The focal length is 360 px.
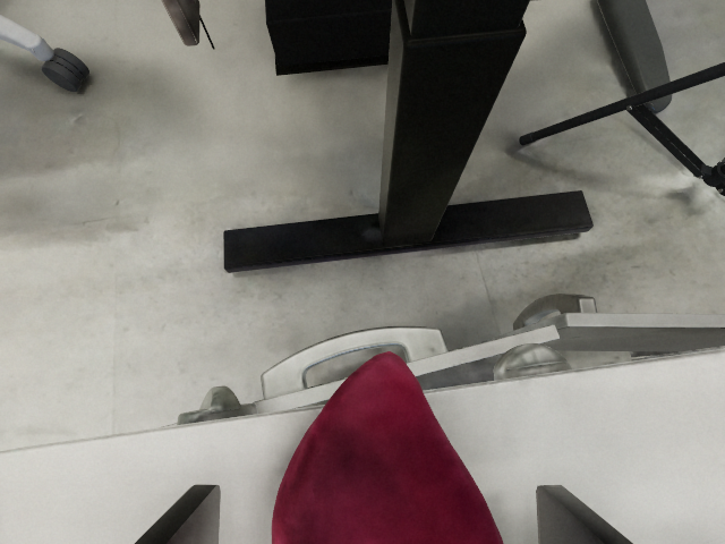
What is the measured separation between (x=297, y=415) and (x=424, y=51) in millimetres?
232

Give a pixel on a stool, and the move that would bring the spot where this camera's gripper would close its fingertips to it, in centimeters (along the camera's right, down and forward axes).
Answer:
(70, 65), offset (-55.4, -45.7, 57.4)

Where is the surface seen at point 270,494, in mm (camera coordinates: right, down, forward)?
(-30, 72, 117)

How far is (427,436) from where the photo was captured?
8.6cm

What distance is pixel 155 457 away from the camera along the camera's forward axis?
4.75 inches

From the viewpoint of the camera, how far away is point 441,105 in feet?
0.940

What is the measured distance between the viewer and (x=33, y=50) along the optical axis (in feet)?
2.102

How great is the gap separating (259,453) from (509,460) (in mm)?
83

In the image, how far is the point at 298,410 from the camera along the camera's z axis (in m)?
0.124

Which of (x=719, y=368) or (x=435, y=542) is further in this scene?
(x=719, y=368)

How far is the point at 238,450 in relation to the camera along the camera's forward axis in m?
0.121

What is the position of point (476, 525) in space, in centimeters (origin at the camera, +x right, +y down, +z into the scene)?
(2.3, 5.2, 7.4)

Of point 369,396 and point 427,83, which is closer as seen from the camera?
point 369,396

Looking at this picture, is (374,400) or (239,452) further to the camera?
(239,452)

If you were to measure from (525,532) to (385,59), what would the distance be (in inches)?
29.40

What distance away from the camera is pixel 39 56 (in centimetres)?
65.3

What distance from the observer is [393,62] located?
0.915 feet

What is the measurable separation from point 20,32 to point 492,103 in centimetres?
83.4
